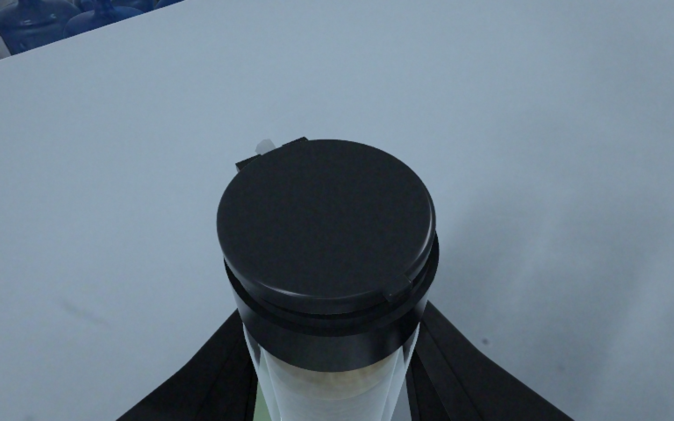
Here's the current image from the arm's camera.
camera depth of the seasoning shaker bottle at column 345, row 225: 2.6 inches
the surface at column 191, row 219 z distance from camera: 9.6 inches
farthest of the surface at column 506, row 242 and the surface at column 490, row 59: the surface at column 490, row 59
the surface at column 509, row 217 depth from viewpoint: 9.8 inches
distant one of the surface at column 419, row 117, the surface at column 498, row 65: the surface at column 498, row 65
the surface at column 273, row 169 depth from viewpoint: 3.0 inches
